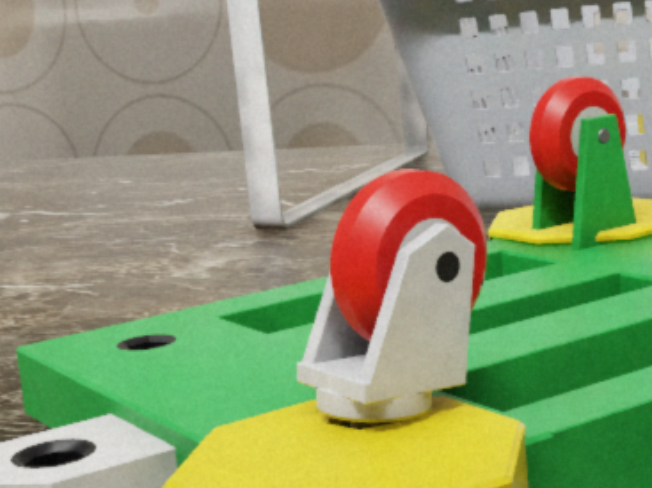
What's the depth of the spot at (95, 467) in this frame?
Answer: 23.8 cm
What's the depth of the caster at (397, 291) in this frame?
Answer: 21.8 cm
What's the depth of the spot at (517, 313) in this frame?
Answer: 31.2 cm
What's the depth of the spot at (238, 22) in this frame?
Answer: 52.8 cm
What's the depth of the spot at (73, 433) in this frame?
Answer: 25.8 cm
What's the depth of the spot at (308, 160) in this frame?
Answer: 75.1 cm
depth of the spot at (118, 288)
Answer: 46.5 cm
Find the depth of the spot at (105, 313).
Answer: 43.0 cm
